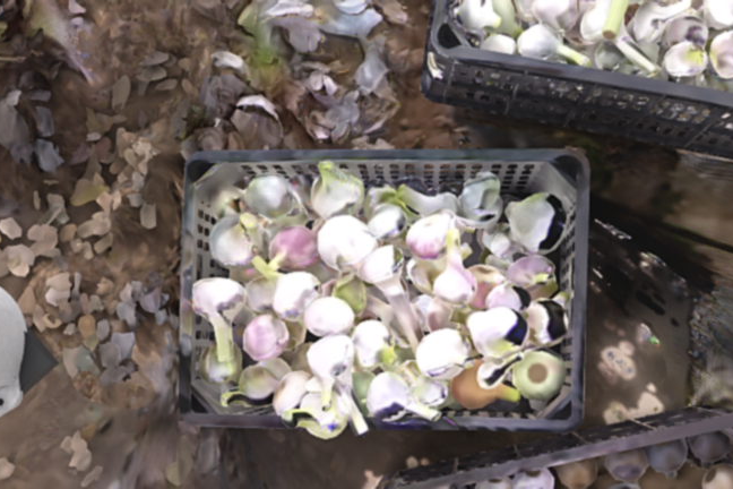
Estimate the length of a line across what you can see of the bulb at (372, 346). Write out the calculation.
True size ≈ 5.0 cm
Edge pixels: (369, 320), (375, 367)
Size in the image = sqrt((375 - 369)^2 + (367 - 320)^2) = 47 px
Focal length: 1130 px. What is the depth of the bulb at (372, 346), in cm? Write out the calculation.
Depth = focal length * true size / size in the image = 1130 * 5.0 / 47 = 120.2 cm
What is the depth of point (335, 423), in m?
1.16
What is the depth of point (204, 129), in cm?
142.7
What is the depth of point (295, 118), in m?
1.43
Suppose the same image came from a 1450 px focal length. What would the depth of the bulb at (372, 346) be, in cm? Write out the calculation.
Depth = focal length * true size / size in the image = 1450 * 5.0 / 47 = 154.3 cm
